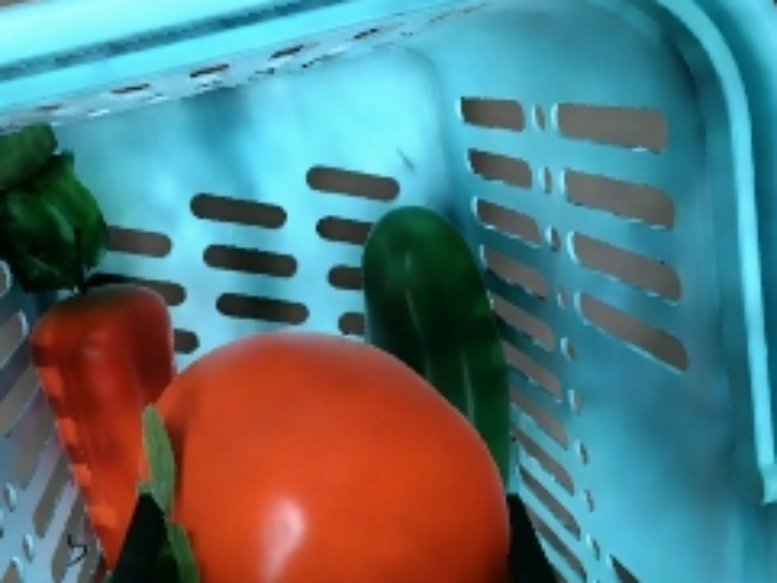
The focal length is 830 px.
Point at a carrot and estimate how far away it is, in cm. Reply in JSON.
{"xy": [85, 355], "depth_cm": 24.7}
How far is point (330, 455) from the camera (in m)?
0.135
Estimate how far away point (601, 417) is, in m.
0.228
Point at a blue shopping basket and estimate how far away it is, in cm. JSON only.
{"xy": [739, 133], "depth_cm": 14.6}
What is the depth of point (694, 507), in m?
0.193
